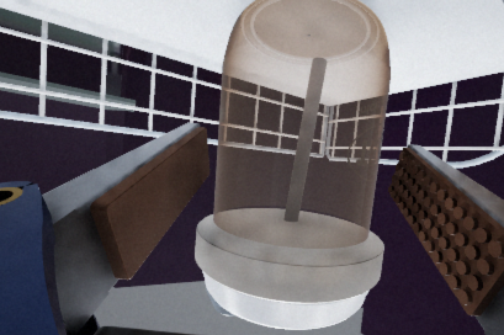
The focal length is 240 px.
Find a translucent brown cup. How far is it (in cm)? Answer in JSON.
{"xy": [307, 232], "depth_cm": 7.6}
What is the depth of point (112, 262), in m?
0.050
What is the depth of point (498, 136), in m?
0.129
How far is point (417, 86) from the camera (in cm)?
16.0
